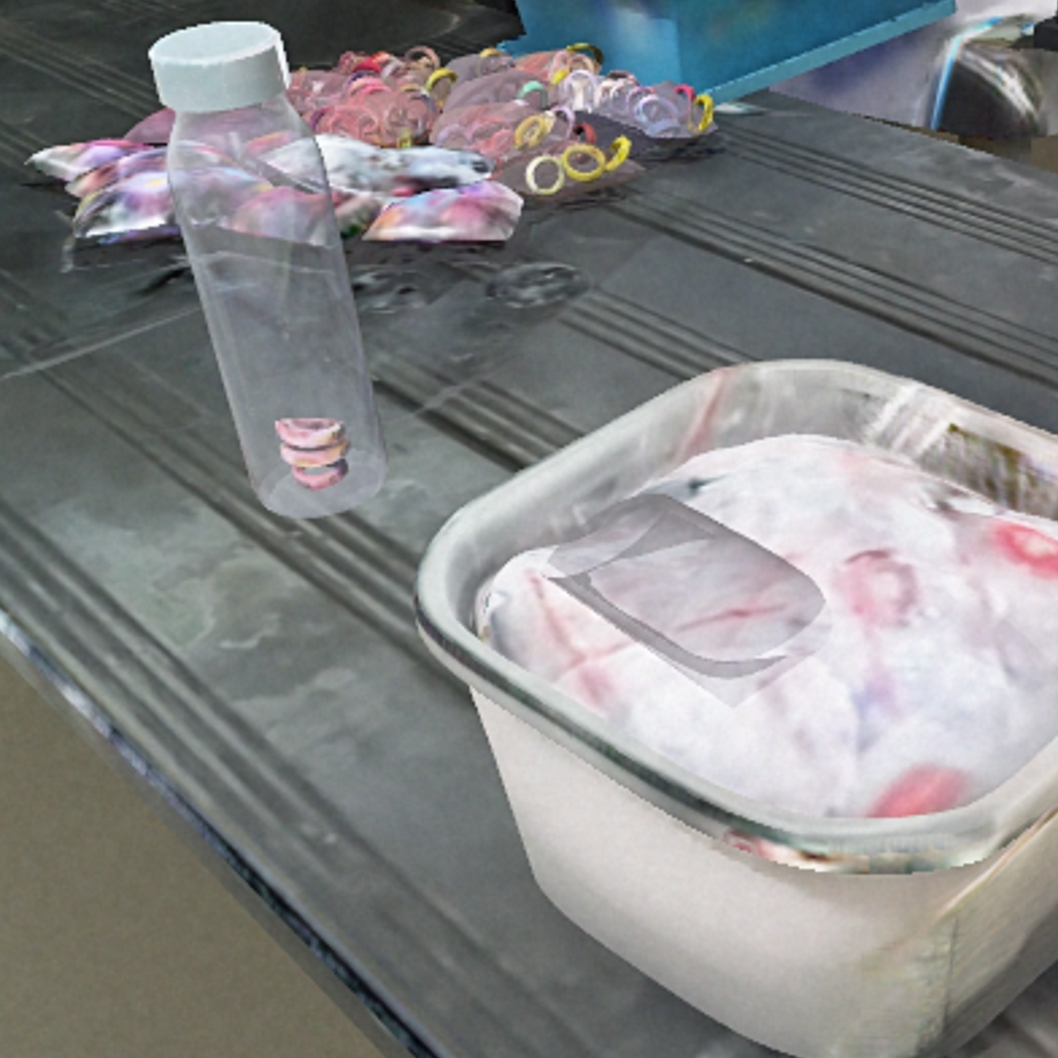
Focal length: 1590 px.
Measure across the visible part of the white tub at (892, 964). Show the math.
Physical size ≈ 15.5 cm
Edge pixels: (659, 984), (919, 383)
Size in the image = √((919 − 659)² + (984 − 383)²) = 655 px
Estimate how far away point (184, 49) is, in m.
0.439
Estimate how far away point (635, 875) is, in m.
0.317
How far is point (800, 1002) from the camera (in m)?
0.313
